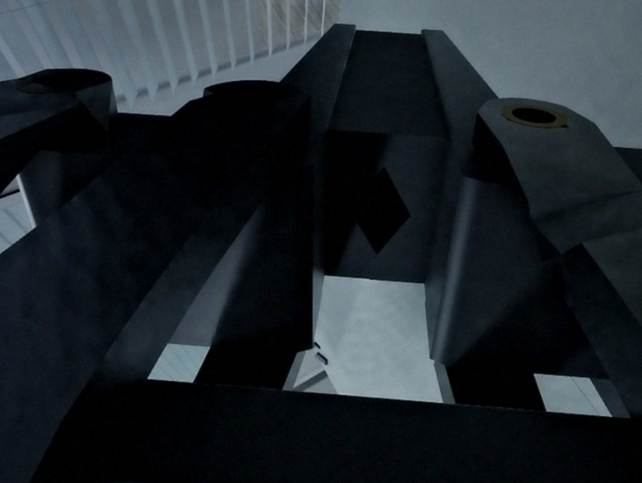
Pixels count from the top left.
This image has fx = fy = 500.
The scene depth at the point at column 249, row 293 is 0.054 meters.
From where the picture was taken, the point at column 302, row 60 is about 0.077 meters away.
Measured from the camera, the farther of the point at column 424, row 428 and the point at column 444, row 267 is the point at column 444, row 267.
The point at column 174, row 260 appears at a camera distance of 0.026 meters.
The point at column 53, row 153 appears at a camera distance of 0.047 meters.
